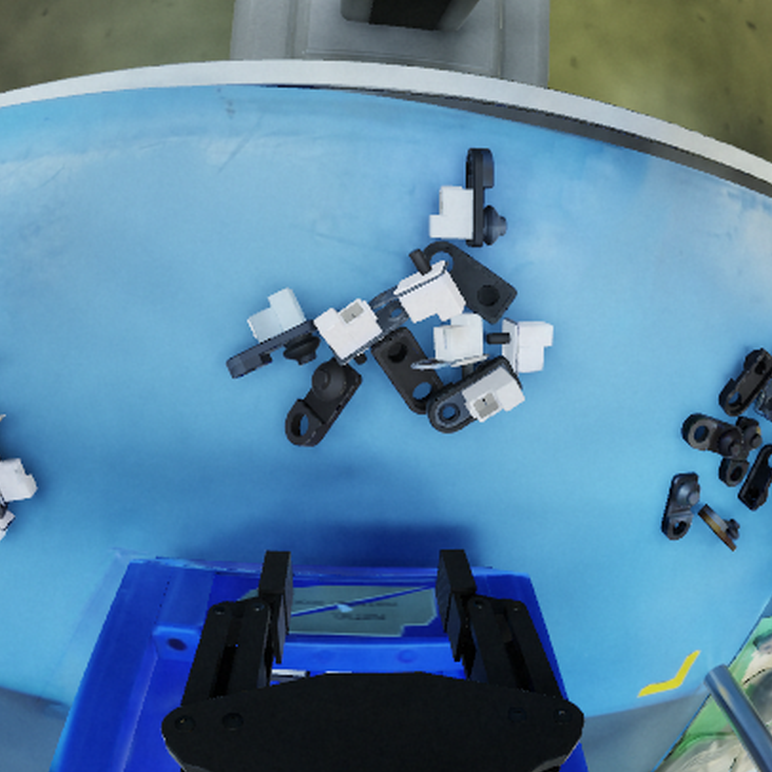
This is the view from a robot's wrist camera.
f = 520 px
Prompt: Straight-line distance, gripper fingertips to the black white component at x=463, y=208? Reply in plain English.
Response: The separation between the fingertips and the black white component at x=463, y=208 measures 157 mm.

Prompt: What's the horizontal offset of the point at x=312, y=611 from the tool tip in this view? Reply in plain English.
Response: The off-center distance of the point at x=312, y=611 from the gripper centerline is 20 mm to the left.

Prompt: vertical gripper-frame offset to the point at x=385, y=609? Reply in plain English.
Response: In the gripper frame, the vertical correction needed to align with the point at x=385, y=609 is 46 mm down.

